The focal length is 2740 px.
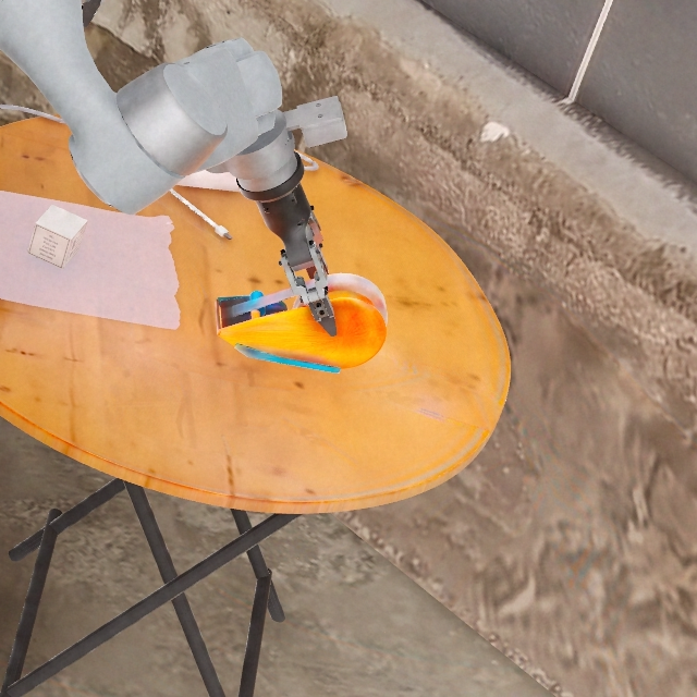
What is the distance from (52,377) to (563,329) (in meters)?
0.79

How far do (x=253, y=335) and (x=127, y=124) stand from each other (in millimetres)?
575

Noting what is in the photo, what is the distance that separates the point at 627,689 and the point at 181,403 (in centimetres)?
87.5

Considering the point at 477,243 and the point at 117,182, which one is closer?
the point at 117,182

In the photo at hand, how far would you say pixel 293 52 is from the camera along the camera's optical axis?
3.49m

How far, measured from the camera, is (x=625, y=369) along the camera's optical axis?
328.2 centimetres

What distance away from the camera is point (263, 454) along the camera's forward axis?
9.091ft

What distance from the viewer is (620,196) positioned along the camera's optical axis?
10.776 feet

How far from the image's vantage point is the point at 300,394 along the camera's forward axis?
286.8 cm

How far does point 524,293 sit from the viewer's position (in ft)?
10.98

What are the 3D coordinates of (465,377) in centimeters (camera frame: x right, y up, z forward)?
(12.8, -3.1, 298.1)

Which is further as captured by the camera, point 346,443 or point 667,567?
point 667,567

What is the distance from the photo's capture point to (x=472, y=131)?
336.4 centimetres

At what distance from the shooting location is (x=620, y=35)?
3294mm

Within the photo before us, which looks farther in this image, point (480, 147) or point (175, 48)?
point (175, 48)

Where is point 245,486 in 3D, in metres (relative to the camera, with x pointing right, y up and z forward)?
(-0.102, -0.137, 2.723)

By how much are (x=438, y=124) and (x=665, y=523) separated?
56.4 cm
